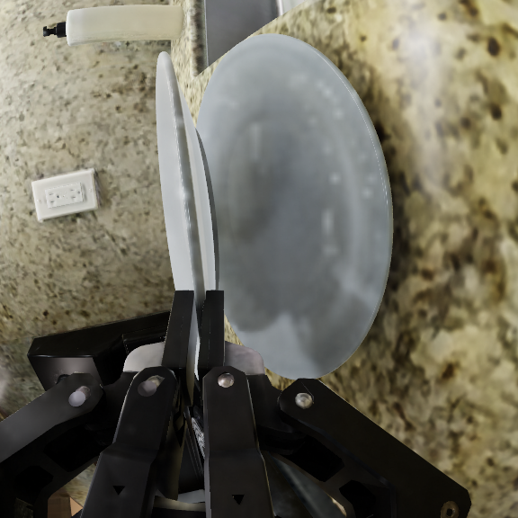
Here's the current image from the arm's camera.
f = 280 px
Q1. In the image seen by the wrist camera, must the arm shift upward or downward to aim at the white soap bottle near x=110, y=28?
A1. Up.

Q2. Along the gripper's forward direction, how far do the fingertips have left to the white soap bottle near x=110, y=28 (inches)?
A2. 12.9 in.

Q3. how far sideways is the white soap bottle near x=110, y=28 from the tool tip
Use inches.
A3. Left: 5.9 in.

